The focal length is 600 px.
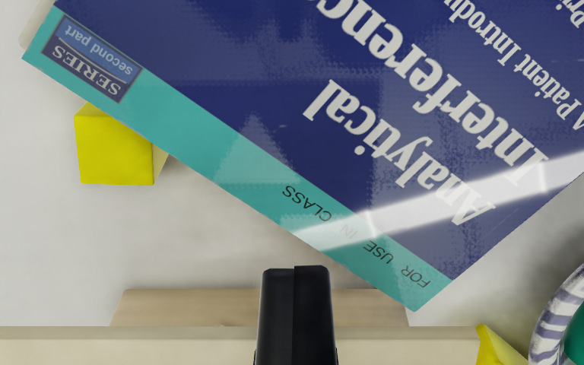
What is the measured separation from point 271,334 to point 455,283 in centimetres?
22.1

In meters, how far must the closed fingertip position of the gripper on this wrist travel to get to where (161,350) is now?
0.045

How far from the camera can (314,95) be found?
0.204m

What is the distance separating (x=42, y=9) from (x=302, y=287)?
14.1 cm

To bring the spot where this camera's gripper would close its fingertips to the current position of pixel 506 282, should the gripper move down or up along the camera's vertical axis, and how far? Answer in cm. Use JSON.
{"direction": "down", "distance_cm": 2.6}

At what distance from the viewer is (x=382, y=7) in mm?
189

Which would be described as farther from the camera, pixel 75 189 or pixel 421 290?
pixel 75 189

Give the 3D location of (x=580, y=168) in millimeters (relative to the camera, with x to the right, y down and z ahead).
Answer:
(106, -5, 220)

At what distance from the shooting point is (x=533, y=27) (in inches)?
7.59

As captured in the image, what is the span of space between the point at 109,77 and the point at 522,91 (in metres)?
0.139

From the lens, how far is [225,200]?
27.6 cm

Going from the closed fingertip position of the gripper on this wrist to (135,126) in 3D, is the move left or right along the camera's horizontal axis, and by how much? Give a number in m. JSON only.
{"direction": "left", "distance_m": 0.055}

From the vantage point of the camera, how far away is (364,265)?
0.242m

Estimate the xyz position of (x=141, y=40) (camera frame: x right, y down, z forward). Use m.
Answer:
(-0.049, -0.046, 0.194)

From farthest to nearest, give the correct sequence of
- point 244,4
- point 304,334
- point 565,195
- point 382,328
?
point 565,195 → point 244,4 → point 382,328 → point 304,334

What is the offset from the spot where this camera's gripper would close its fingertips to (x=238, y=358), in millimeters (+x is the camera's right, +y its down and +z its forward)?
(-14, 19, 28)

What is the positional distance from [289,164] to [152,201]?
88 mm

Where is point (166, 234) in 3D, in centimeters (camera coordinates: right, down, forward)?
(-6.0, 2.5, 28.6)

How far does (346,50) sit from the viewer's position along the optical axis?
0.196 metres

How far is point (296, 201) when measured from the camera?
0.741ft

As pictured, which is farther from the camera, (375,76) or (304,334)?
(375,76)

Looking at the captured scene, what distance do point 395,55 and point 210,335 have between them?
10.9 centimetres

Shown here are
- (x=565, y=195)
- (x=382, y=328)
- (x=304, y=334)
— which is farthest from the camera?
(x=565, y=195)

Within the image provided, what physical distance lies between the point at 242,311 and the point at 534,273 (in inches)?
5.68

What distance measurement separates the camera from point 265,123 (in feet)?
0.687

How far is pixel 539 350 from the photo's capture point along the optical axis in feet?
0.885

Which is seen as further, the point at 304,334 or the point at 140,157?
the point at 140,157
